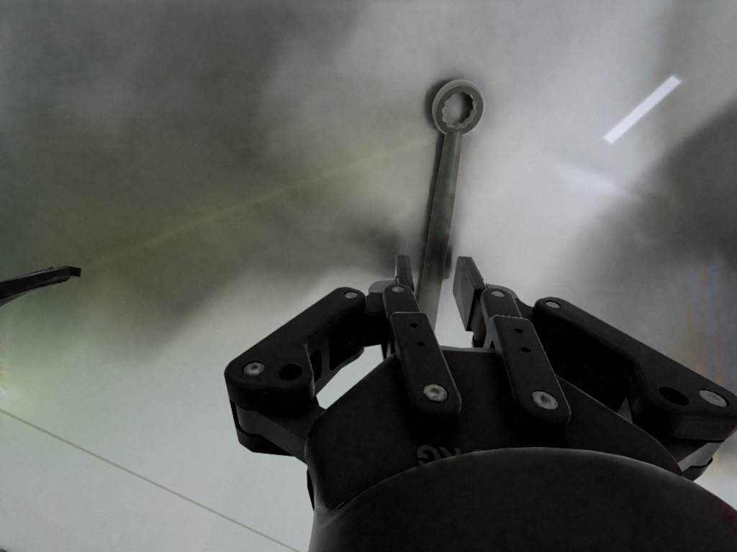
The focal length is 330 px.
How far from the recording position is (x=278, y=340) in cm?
9.9

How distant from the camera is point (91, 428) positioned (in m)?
0.263

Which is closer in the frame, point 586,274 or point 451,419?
point 451,419

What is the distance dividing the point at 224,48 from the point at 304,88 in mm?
37

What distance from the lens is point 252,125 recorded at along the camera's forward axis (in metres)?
0.158

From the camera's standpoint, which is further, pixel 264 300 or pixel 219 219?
pixel 264 300

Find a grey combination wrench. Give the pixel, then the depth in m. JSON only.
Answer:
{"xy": [455, 134], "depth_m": 0.148}

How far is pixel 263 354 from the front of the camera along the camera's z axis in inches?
3.68

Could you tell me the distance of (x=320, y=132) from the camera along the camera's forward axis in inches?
6.20

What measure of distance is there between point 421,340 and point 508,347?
0.024 metres

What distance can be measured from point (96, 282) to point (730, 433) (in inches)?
11.15

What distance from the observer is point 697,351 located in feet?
0.659

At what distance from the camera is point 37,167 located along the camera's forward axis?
172 millimetres

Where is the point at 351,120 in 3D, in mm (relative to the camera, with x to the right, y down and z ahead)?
(-8, -72, 154)

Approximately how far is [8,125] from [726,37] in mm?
322

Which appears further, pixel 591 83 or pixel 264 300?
pixel 264 300

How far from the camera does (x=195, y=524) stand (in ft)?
1.044

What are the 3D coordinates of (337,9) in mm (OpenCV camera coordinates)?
(-13, -109, 136)
